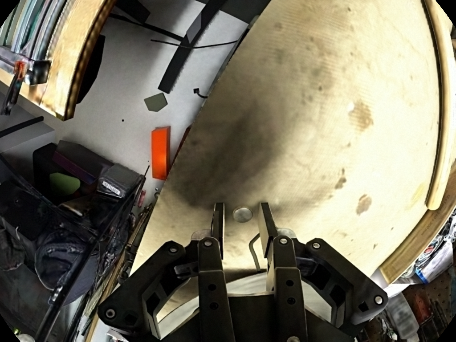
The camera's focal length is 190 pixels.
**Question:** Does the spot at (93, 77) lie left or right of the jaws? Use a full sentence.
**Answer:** In this image, the spot at (93, 77) sits on the gripper's left.

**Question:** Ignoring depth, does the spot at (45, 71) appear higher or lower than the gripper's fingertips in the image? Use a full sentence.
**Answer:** In the image, the spot at (45, 71) appears higher than the gripper's fingertips.

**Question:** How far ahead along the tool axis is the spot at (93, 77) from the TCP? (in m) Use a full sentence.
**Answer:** For the fingertips to be even with the spot at (93, 77), the arm must advance 0.223 m.

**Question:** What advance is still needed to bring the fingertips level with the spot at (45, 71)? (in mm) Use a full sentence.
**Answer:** Along the tool axis, the spot at (45, 71) sits beyond the tool tip by 104 mm.

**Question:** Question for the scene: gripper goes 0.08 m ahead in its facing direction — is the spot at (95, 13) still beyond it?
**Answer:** Yes.

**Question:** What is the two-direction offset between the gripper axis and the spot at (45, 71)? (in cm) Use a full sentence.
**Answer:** It's 31.0 cm left and 16.6 cm up in the gripper's frame.

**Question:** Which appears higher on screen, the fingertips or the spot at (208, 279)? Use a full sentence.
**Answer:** In the 2D image, the fingertips appear higher than the spot at (208, 279).

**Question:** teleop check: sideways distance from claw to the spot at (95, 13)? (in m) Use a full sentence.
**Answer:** I need to move sideways to line up with the spot at (95, 13), and the move is 0.201 m left.

